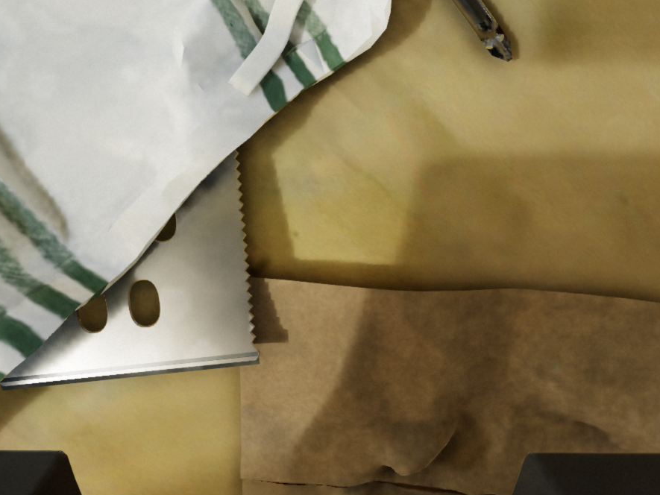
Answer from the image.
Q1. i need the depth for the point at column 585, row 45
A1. approximately 151 millimeters

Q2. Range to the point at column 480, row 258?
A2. approximately 163 millimeters

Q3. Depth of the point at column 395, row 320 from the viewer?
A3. approximately 152 millimeters

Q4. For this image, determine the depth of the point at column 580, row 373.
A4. approximately 157 millimeters

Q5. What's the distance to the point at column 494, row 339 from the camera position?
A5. approximately 158 millimeters

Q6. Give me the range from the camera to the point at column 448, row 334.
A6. approximately 155 millimeters

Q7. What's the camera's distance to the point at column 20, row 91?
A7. approximately 127 millimeters

